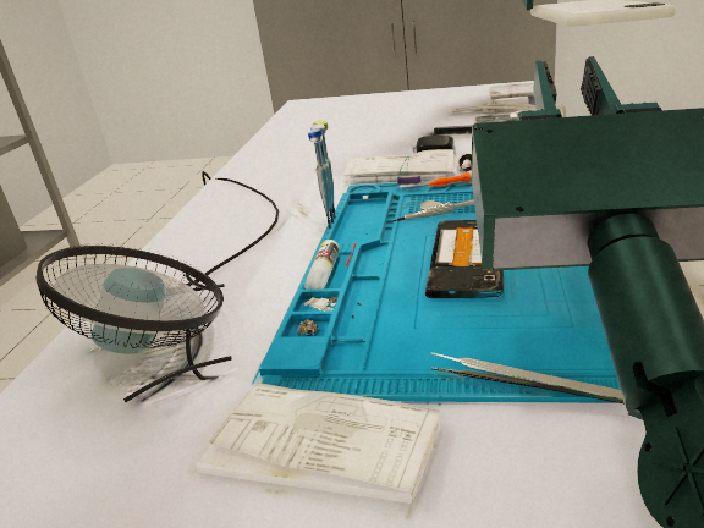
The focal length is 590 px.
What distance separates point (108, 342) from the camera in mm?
520

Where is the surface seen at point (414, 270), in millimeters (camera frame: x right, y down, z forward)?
(67, 7, 620)

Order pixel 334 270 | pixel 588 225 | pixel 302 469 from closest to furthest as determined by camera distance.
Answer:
1. pixel 588 225
2. pixel 302 469
3. pixel 334 270

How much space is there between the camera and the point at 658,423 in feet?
0.788

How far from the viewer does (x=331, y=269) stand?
24.74 inches

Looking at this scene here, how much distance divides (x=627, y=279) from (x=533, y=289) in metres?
0.293

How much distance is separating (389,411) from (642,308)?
0.707 feet

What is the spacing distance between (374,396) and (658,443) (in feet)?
0.799

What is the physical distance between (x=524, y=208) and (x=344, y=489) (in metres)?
0.213

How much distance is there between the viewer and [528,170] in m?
0.328

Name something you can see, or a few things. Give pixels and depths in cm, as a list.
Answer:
- bottle (323, 254): 63.2 cm
- desk fan (172, 307): 52.5 cm
- metal tweezers (597, 391): 41.1 cm
- white back cover (652, 11): 40.5 cm

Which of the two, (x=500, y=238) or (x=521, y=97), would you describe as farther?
(x=521, y=97)

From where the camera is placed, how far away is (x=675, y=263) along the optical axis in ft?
0.899

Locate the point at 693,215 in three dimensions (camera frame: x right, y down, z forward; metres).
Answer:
(0.180, -0.025, 0.297)

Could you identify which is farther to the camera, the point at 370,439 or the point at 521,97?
the point at 521,97

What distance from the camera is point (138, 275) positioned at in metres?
0.536

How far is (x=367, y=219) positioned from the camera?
754mm

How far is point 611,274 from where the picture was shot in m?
0.278
